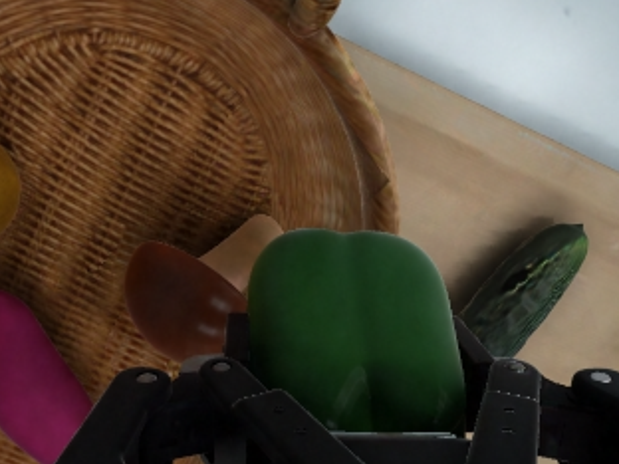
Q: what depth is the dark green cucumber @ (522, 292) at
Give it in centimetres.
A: Around 32.3 centimetres
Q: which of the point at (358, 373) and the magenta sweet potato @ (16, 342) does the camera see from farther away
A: The magenta sweet potato @ (16, 342)
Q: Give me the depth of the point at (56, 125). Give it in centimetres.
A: Around 29.1 centimetres
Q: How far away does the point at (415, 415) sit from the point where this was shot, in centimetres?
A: Around 14.9 centimetres
